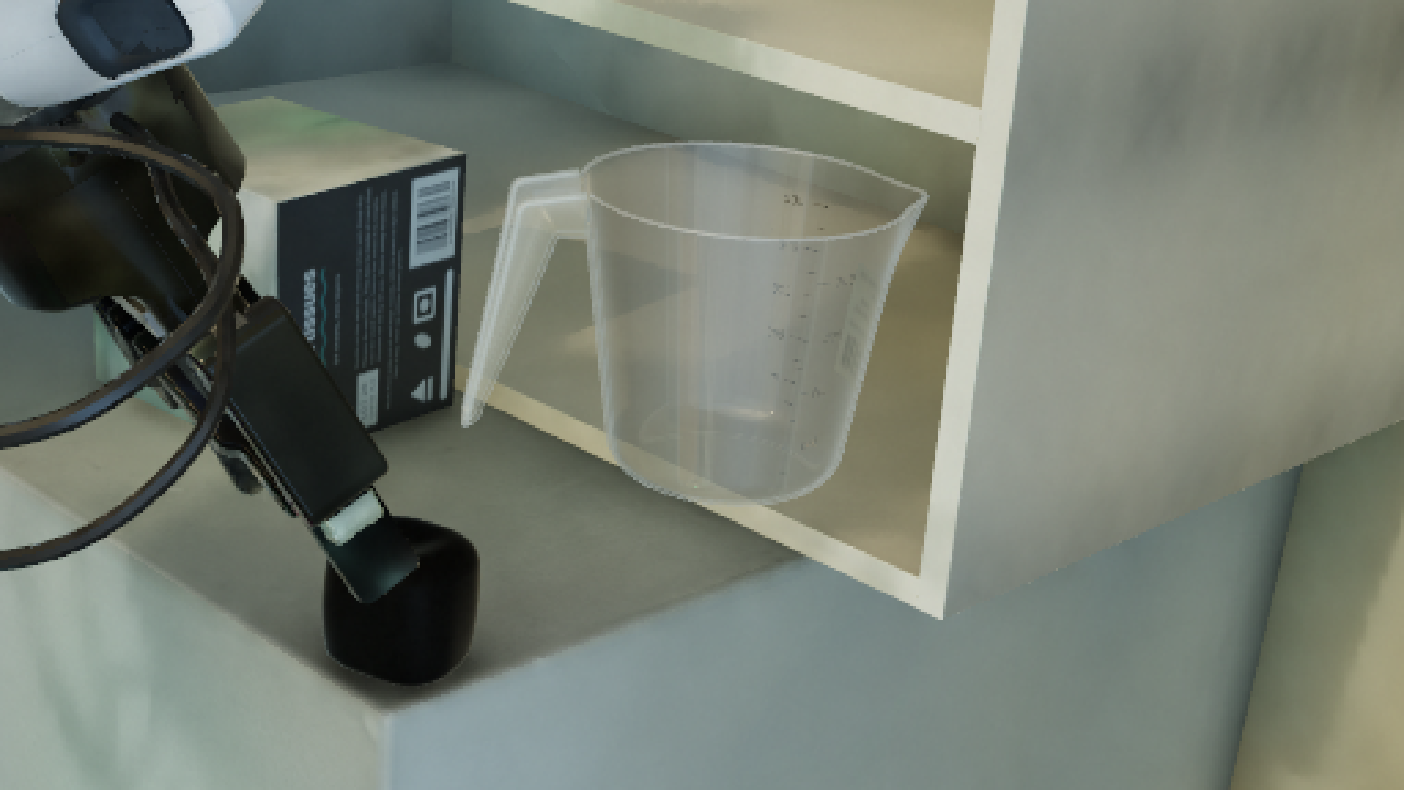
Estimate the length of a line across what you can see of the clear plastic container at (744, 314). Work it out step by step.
Real span ~ 15.2 cm
Opposite edges: (499, 242), (866, 364)
Apparent span = sqrt((866 - 499)**2 + (364 - 242)**2) = 387 px
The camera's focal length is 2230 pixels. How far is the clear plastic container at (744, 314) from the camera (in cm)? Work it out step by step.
Distance = focal length * real span / apparent span = 2230 * 15.2 / 387 = 87.6 cm
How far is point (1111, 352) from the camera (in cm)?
88.1
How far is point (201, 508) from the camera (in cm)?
89.3
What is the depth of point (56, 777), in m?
0.941
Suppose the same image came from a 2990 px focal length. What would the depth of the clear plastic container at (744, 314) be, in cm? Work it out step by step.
Distance = focal length * real span / apparent span = 2990 * 15.2 / 387 = 117.4 cm
